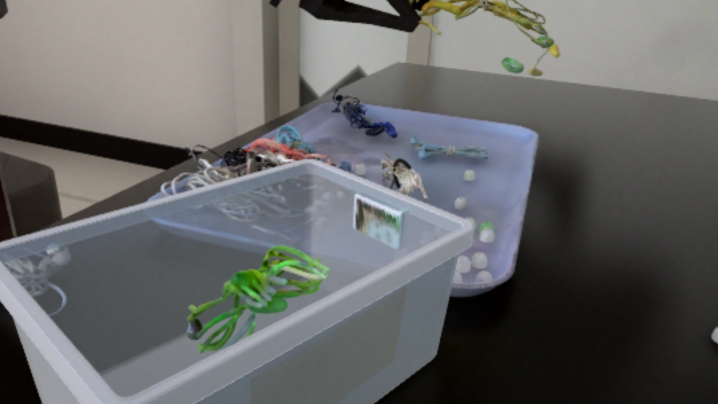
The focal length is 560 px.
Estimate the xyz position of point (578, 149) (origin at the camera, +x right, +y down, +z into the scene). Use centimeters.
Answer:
(25.0, -6.0, 62.8)

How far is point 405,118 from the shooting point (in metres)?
0.680

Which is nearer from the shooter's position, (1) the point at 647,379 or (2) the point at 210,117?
(1) the point at 647,379

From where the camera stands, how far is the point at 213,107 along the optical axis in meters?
1.582

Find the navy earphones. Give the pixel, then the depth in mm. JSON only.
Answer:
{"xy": [346, 102], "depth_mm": 640}

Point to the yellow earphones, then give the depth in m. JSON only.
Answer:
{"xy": [523, 19], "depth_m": 0.409}

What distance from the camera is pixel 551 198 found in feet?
1.608

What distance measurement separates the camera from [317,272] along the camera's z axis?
0.303 m

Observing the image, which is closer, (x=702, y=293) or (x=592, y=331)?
(x=592, y=331)

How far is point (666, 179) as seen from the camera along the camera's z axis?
549mm

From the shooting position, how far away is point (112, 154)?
176.2 centimetres

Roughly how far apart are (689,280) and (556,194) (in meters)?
0.149

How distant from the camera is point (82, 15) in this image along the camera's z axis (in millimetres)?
1625

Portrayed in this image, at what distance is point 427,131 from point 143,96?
124.9cm

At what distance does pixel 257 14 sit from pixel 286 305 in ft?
4.102

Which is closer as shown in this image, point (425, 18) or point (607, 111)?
point (607, 111)

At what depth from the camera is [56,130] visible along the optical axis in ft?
5.936

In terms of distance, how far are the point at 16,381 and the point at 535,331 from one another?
0.859ft

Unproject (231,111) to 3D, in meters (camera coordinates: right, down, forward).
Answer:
(-0.354, -0.252, 1.565)

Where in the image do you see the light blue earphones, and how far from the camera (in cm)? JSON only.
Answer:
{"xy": [433, 149], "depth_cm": 55.8}
